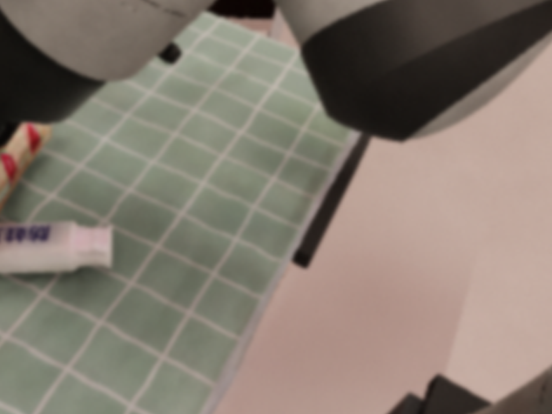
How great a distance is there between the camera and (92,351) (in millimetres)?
364

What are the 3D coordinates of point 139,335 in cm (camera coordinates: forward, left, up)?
(38.2, 9.3, -8.7)

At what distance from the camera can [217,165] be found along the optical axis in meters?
0.508

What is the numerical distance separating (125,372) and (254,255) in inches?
5.48

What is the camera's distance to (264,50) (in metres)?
0.641

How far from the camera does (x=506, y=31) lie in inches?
9.23

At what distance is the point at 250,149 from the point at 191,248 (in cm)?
12.9

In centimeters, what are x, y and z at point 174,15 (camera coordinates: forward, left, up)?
(22.5, 3.9, 7.3)

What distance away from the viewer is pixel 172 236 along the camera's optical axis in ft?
1.462

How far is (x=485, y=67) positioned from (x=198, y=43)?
1.421 feet

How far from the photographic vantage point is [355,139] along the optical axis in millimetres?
575

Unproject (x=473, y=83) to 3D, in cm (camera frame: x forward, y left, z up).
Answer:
(24.4, -7.4, 4.7)

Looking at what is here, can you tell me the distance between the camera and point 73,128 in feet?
1.635

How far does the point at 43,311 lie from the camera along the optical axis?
37.7 cm

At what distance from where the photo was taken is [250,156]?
0.526 m

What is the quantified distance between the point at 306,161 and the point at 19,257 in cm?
26.7
